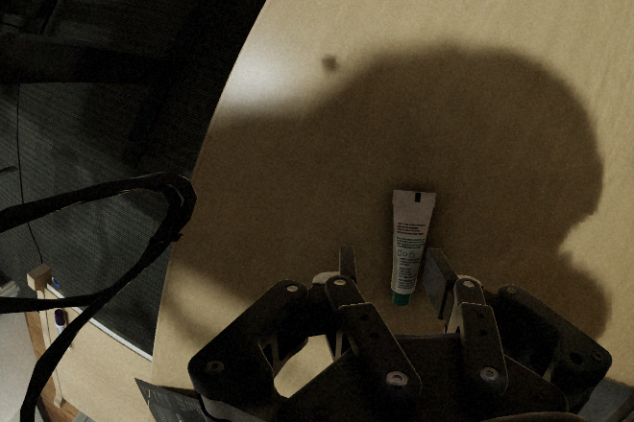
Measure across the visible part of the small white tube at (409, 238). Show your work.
True span ≈ 5.9 cm
Edges: (404, 294), (414, 191)
Span in the image = √((414 − 404)² + (294 − 191)²) = 103 px
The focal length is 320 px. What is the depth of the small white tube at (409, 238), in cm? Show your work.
Depth = focal length × true span ÷ span in the image = 320 × 5.9 ÷ 103 = 18.3 cm
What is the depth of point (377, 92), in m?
0.154
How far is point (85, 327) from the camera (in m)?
0.333
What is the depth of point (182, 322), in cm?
21.7
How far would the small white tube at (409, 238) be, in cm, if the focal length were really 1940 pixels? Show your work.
Depth = focal length × true span ÷ span in the image = 1940 × 5.9 ÷ 103 = 111.1 cm
